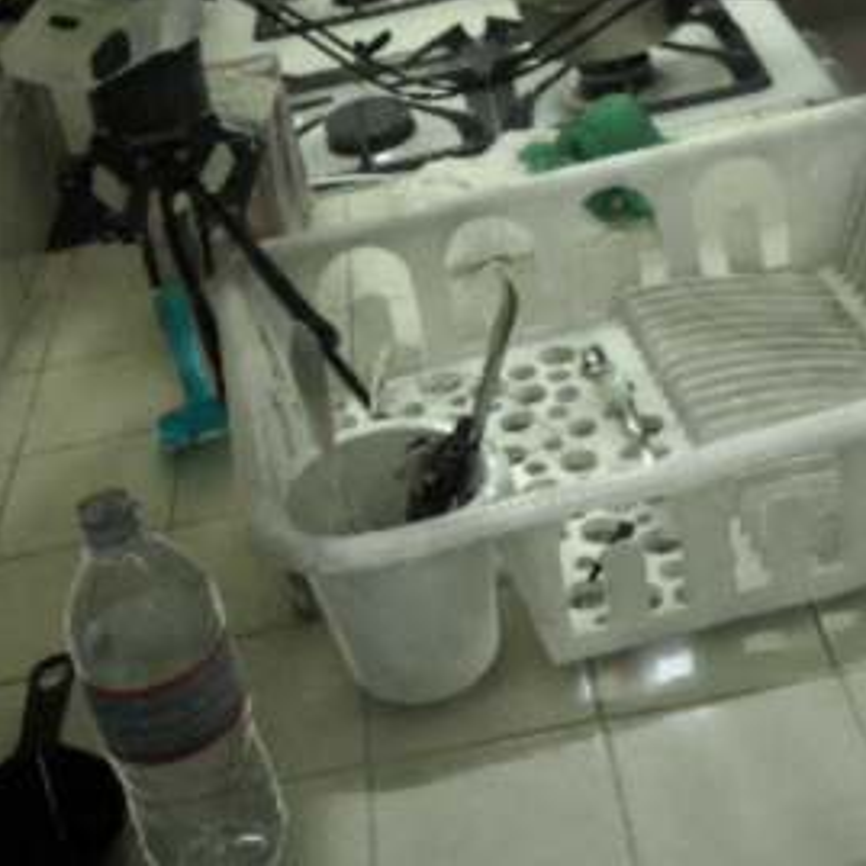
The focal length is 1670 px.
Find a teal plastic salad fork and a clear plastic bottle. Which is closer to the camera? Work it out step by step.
Teal plastic salad fork: at (175, 429), depth ≈ 104.4 cm
Clear plastic bottle: at (188, 725), depth ≈ 66.1 cm
Depths: 66.1 < 104.4
Closer to the camera: clear plastic bottle
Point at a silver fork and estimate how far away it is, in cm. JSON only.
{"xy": [626, 407], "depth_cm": 94.2}
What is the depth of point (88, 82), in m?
0.950
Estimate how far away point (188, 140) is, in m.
1.059
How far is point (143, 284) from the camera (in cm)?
125.5
